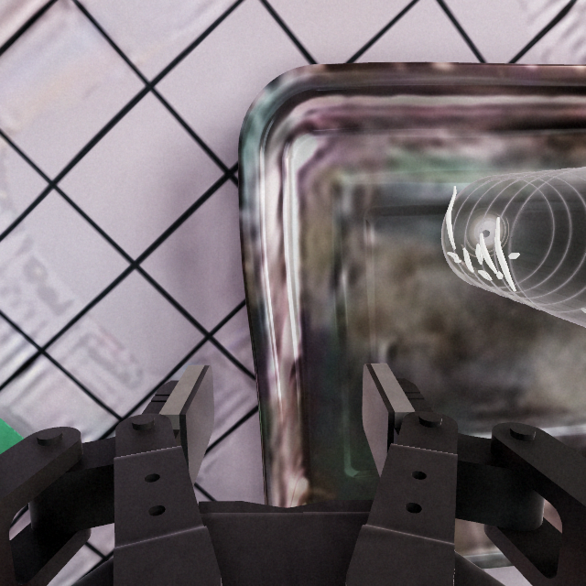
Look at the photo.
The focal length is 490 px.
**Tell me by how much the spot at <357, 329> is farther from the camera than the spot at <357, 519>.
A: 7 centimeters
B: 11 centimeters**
B

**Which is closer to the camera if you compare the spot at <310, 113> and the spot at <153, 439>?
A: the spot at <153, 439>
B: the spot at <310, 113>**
A

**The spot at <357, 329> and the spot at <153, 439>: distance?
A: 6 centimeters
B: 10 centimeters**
B

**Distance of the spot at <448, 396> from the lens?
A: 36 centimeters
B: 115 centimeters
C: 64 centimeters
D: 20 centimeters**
D

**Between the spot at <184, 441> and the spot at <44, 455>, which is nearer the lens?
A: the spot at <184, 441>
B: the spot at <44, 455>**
B

